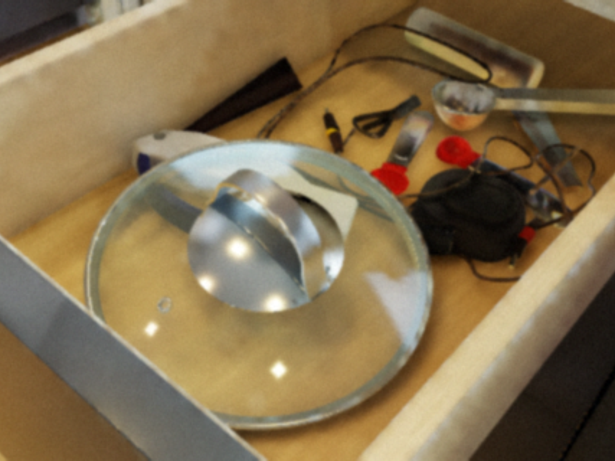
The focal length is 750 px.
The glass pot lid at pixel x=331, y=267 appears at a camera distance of 35.8 cm.
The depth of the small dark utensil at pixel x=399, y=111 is 49.9 cm.
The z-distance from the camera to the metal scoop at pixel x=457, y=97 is 50.4 cm.
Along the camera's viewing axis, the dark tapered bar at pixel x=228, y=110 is 48.6 cm out.
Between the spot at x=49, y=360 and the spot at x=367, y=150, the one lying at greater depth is the spot at x=367, y=150.
